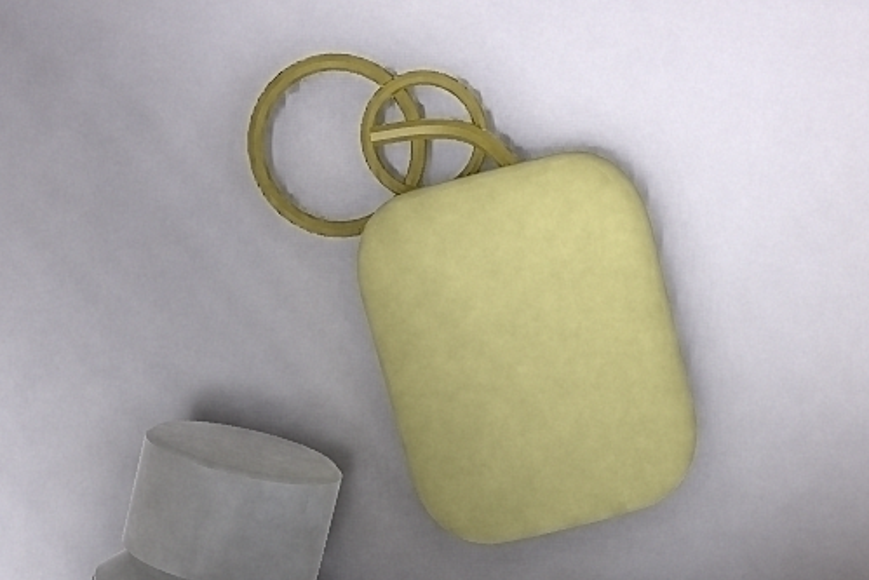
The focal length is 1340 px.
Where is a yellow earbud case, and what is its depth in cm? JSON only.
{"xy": [495, 394], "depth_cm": 20.1}
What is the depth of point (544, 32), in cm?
21.5
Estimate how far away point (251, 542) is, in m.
0.197
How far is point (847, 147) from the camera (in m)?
0.218
